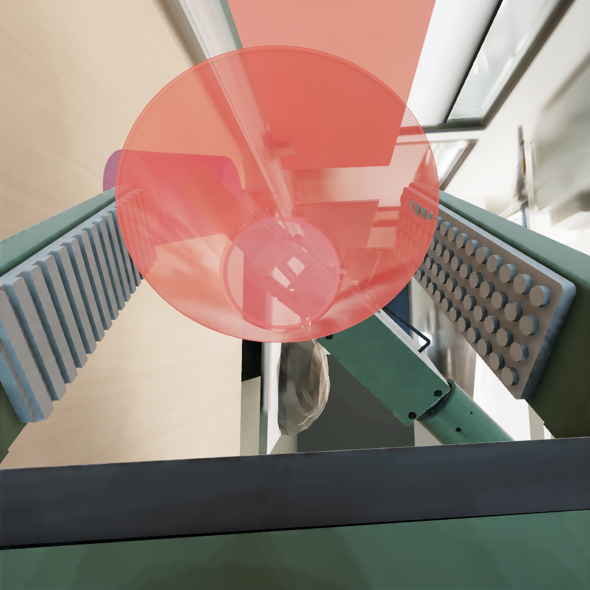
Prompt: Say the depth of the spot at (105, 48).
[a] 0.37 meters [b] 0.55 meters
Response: [a] 0.37 meters

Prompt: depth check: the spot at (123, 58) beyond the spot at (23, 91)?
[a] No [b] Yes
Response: [b] Yes

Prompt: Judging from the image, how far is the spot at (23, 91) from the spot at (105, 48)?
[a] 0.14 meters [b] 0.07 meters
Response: [a] 0.14 meters

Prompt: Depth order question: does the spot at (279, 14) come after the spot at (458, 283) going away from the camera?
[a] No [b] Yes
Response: [b] Yes

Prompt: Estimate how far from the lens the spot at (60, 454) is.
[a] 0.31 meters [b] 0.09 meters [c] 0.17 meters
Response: [a] 0.31 meters

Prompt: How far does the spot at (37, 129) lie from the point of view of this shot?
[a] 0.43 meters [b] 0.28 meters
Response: [b] 0.28 meters

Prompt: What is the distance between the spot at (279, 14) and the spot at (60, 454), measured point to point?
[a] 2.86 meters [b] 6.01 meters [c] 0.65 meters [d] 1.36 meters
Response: [c] 0.65 meters

